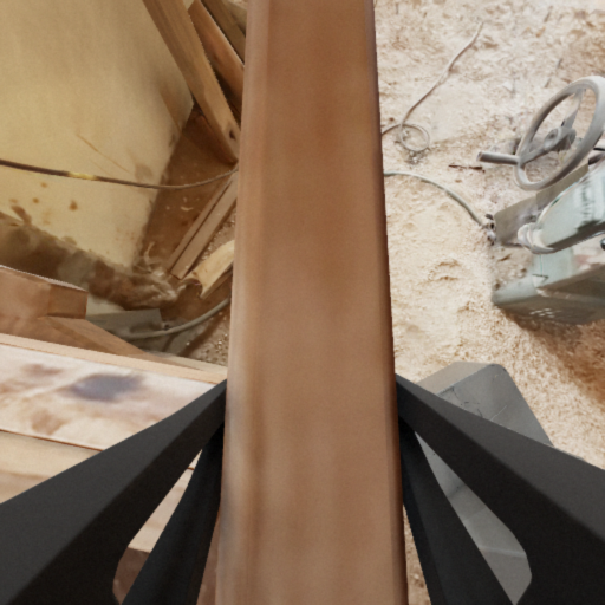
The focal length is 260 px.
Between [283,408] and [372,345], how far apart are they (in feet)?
0.100

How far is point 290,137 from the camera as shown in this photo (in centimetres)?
8.4

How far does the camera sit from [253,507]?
6.6 centimetres

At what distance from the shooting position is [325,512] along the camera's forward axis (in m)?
0.066

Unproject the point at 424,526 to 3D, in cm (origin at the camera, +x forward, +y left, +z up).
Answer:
(6.4, -3.1, -5.6)

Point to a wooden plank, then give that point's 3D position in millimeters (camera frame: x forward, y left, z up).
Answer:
(218, 209), at (1176, 387, 425)

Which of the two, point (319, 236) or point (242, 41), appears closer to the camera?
point (319, 236)

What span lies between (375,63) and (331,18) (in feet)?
0.072

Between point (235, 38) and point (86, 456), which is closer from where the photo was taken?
point (86, 456)

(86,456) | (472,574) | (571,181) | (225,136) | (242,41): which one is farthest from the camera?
(242,41)

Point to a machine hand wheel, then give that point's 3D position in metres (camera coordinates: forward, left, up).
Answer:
(568,160), at (0.620, -0.645, 0.344)

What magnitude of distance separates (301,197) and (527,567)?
0.958 m

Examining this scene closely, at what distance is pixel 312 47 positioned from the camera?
90 millimetres

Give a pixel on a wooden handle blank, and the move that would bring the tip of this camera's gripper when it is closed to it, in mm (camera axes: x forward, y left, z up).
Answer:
[294, 418], offset (-27, 4, 0)

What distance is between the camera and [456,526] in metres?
0.064

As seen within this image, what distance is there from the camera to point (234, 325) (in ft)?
0.270

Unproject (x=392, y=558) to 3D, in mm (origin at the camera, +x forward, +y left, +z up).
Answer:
(64, -23, -64)

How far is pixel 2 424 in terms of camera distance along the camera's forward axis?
0.152 m

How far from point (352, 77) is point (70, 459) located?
0.237 m

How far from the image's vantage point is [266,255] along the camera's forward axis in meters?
0.078
